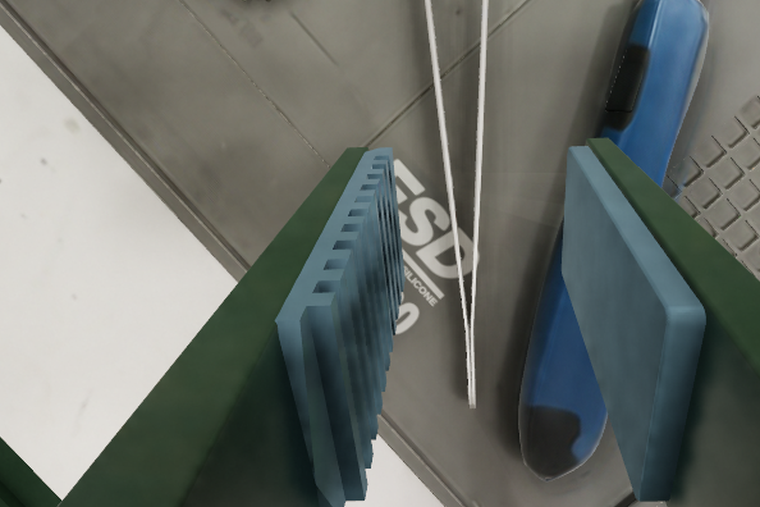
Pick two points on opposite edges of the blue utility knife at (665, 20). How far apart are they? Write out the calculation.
True span ~ 2.0 cm
Edge pixels: (633, 10), (708, 35)
Span in the image = sqrt((708 - 633)**2 + (35 - 10)**2) = 79 px
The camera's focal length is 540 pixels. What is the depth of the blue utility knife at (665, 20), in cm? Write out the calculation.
Depth = focal length * true span / span in the image = 540 * 2.0 / 79 = 13.7 cm
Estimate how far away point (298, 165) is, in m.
0.149
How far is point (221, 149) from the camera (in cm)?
15.0
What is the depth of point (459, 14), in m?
0.146
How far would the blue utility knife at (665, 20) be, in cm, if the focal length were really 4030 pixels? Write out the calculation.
Depth = focal length * true span / span in the image = 4030 * 2.0 / 79 = 102.0 cm
